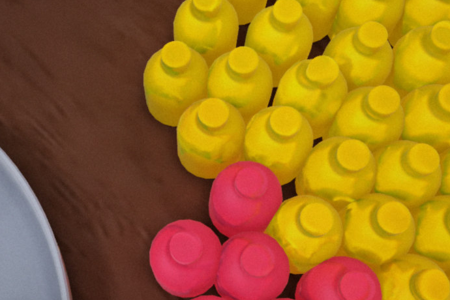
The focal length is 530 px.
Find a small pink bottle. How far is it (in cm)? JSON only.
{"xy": [197, 253], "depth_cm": 18.1}
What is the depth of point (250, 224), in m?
0.20
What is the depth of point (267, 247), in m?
0.18
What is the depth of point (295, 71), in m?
0.21
